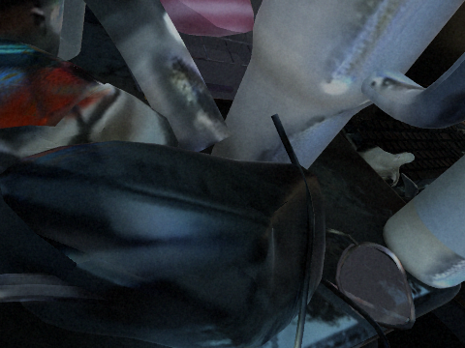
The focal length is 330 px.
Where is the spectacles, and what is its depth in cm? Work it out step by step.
Location: (368, 288)
Edges: (350, 298), (392, 251)
Span in the image = √((392 − 350)² + (298 − 251)²) = 63 px
Real span ≈ 4.5 cm
Depth = focal length × real span ÷ span in the image = 330 × 4.5 ÷ 63 = 23.6 cm
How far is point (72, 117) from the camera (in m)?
0.163
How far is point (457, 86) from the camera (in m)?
0.140
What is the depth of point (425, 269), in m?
0.251
